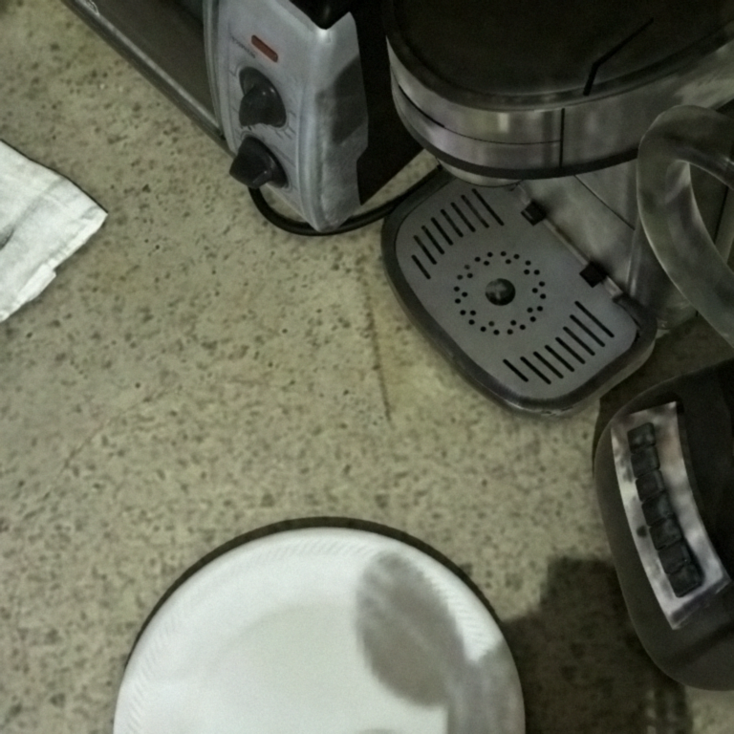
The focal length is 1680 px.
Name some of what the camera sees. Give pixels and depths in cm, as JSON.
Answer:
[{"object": "blender", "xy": [675, 203], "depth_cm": 73.6}, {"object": "coffee maker drip tray", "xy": [541, 249], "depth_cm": 100.6}]

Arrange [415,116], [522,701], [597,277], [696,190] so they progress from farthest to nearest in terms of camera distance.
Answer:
[597,277] > [522,701] > [696,190] > [415,116]

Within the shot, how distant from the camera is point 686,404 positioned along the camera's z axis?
88.3cm

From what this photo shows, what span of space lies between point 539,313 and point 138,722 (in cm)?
32.7

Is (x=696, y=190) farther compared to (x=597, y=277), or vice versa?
(x=597, y=277)

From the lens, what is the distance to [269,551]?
0.946 meters

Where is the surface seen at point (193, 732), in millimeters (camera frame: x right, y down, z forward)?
(-96, 201, 925)

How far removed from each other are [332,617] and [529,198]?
0.920 feet

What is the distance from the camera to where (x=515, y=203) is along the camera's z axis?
102.0 cm

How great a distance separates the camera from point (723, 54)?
71.6 centimetres

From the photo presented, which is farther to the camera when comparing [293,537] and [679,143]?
[293,537]

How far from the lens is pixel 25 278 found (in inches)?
40.81

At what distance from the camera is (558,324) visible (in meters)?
0.986

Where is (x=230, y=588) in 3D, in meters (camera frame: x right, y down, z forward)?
(-0.076, 0.124, 0.942)

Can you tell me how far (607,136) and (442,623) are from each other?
31.5 centimetres

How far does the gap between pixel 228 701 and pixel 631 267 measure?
13.09 inches

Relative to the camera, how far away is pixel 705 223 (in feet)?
2.911

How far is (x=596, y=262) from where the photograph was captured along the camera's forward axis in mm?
995
